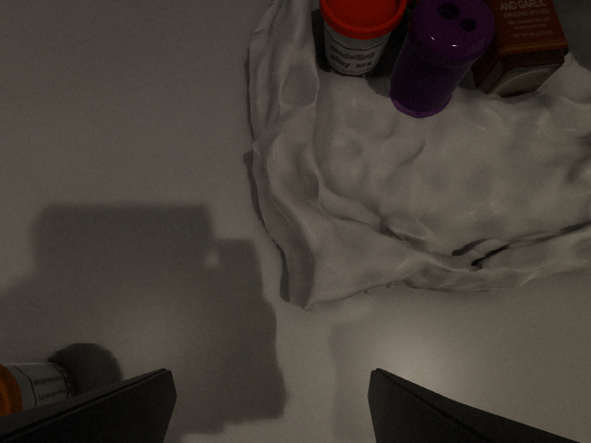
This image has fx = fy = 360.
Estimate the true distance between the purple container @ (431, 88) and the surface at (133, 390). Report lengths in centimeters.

It's about 21.9cm.

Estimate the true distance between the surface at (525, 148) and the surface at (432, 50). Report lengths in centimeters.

It's about 9.8cm.

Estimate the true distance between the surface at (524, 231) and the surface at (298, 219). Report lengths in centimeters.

It's about 13.8cm.

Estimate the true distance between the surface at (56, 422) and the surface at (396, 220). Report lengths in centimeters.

It's about 18.4cm.

